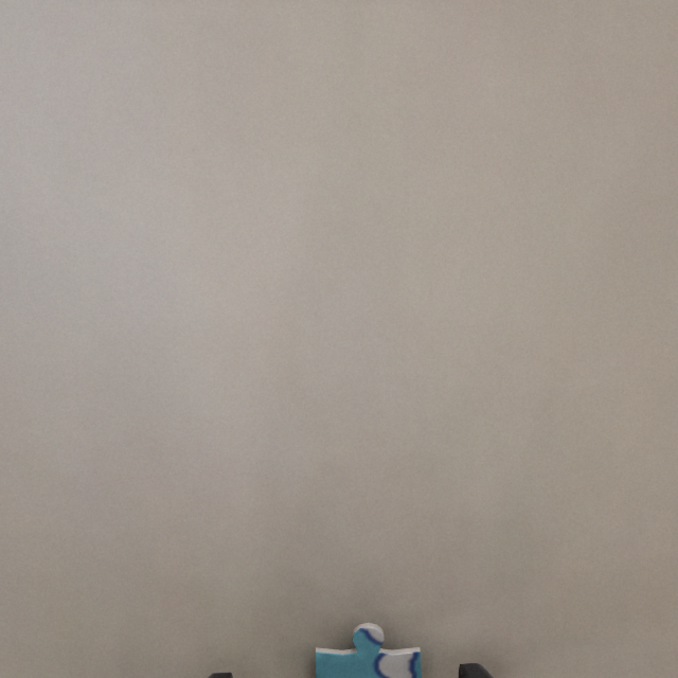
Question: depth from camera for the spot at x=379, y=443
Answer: 98 millimeters

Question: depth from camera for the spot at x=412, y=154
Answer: 86 millimeters

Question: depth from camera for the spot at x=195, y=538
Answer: 102 millimeters

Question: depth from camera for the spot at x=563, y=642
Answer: 108 millimeters

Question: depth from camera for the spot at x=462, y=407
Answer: 96 millimeters

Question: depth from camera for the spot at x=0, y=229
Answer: 88 millimeters

